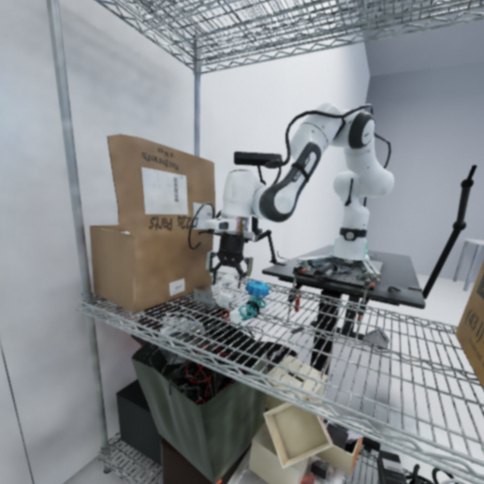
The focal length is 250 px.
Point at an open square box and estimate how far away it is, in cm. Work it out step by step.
Pixel: (310, 432)
Endpoints: (272, 440), (322, 421)
Apparent span = √((322 − 272)² + (440 − 421)²) = 53 px
Real span ≈ 12.4 cm
Distance from the camera = focal length × real span ÷ apparent span = 250 × 12.4 ÷ 53 = 58.5 cm
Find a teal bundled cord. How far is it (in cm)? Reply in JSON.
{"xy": [240, 314], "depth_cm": 61.3}
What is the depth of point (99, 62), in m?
0.738
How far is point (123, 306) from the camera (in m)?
0.695
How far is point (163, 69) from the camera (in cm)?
92.1
